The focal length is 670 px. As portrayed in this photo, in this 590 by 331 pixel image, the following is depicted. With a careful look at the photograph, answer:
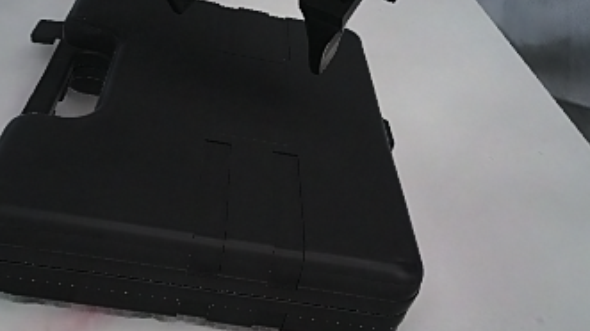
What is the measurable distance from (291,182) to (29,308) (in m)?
0.141

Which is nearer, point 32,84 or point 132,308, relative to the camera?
point 132,308

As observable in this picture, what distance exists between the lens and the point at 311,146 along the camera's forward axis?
1.228ft

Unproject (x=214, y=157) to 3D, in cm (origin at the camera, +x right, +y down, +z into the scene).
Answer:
(-4.2, -0.4, 34.7)

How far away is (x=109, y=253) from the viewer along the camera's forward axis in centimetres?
29.3

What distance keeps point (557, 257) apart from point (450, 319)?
0.113 metres

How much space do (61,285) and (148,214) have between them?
54 mm

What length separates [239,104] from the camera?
39.3 cm

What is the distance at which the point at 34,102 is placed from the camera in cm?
37.5

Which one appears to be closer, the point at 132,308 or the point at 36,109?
the point at 132,308

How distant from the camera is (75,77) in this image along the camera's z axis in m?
0.438

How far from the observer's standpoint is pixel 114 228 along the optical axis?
291 mm

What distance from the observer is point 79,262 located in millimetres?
295

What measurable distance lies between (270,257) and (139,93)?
0.439 ft

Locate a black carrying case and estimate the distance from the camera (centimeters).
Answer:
(198, 221), 30.6 centimeters

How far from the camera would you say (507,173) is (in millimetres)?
514

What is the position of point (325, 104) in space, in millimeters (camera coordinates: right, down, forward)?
(18, -38, 417)
